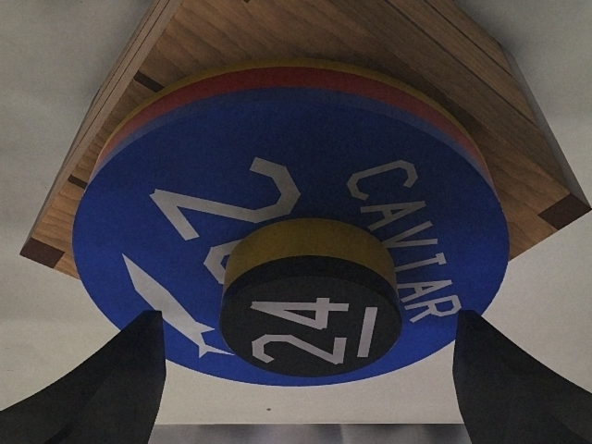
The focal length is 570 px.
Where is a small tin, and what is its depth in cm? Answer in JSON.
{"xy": [300, 274], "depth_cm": 13.8}
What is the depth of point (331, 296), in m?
0.143
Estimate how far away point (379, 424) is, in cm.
49.7
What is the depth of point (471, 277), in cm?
16.9
